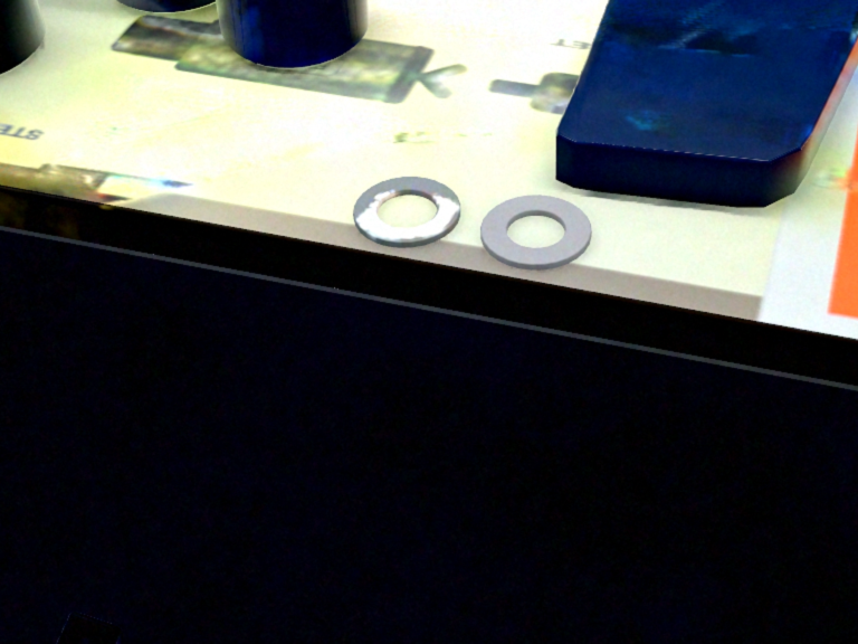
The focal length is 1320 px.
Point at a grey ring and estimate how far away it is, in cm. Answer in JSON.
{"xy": [488, 230], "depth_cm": 69.1}
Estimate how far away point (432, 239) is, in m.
0.689
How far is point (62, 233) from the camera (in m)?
0.737
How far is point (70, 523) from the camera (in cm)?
150.3
